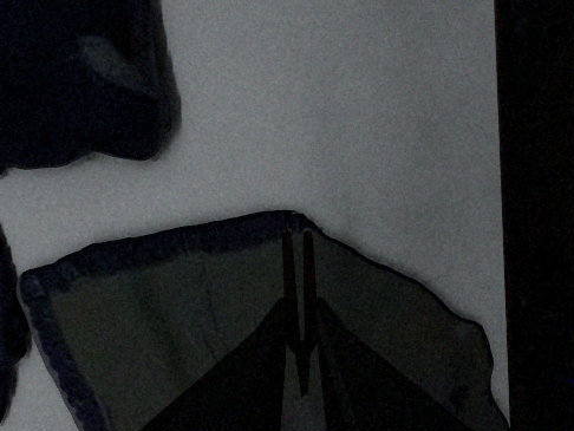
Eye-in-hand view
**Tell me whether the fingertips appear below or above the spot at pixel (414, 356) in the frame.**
The fingertips appear above the spot at pixel (414, 356) in the frame.

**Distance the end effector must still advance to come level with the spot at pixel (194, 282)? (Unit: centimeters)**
Roughly 6.2 cm ahead of the tips.

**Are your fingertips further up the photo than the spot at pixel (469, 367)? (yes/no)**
Yes.

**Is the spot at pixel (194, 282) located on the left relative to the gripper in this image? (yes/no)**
yes

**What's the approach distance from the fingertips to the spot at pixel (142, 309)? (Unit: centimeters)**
Roughly 5.6 cm.

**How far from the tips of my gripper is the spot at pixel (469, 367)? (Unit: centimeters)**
18.9 cm away.

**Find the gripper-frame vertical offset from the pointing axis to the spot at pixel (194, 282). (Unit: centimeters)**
You'd move 3.0 cm down.

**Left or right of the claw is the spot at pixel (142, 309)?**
Left, no doubt.

